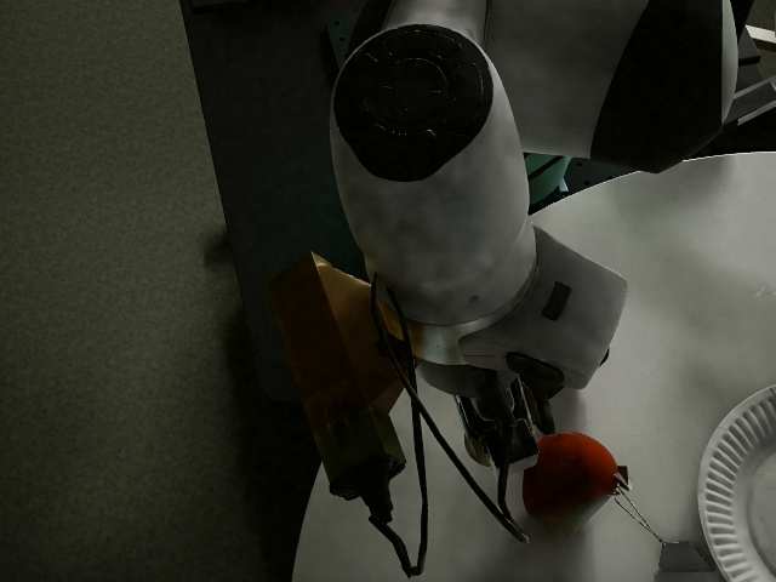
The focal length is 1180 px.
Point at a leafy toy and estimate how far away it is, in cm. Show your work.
Location: (568, 464)
Opposite edges: (545, 532), (626, 465)
Size in pixels = √((626 − 545)² + (532 − 465)²) = 105 px
True size ≈ 7.8 cm
Depth = focal length × true size ÷ size in pixels = 1180 × 7.8 ÷ 105 = 87.7 cm
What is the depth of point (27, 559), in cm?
198.0
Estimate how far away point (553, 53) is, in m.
0.55
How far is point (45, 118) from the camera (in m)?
2.48
